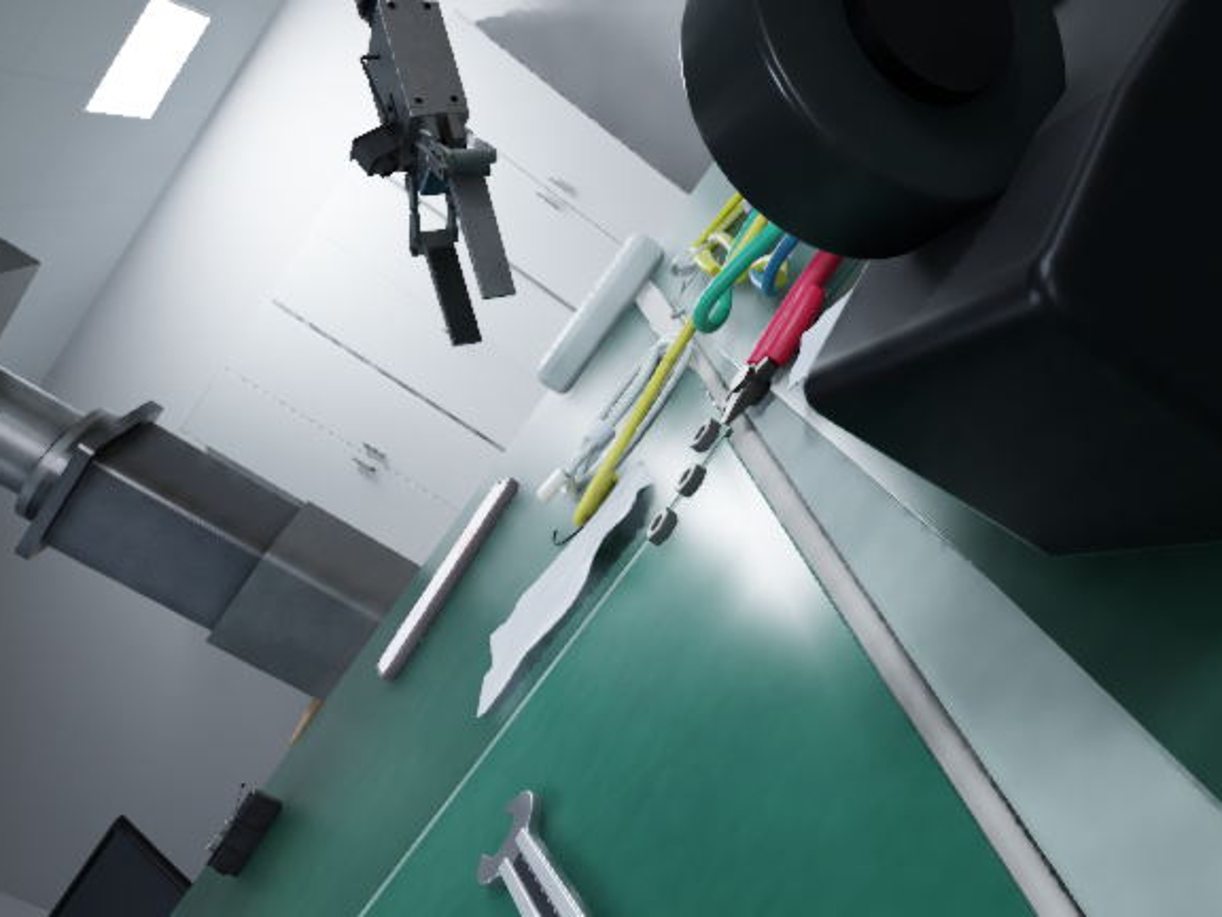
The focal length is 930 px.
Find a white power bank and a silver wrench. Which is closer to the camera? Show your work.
White power bank: at (567, 361), depth ≈ 76.8 cm
Silver wrench: at (544, 879), depth ≈ 22.2 cm
Compare the depths: 22.2 < 76.8
Answer: silver wrench
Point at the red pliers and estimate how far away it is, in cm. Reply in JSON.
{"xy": [747, 381], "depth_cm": 31.6}
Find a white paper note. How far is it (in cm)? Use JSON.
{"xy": [533, 601], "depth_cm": 40.9}
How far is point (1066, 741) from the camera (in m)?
0.125
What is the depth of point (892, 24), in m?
0.099
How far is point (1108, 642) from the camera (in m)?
0.127
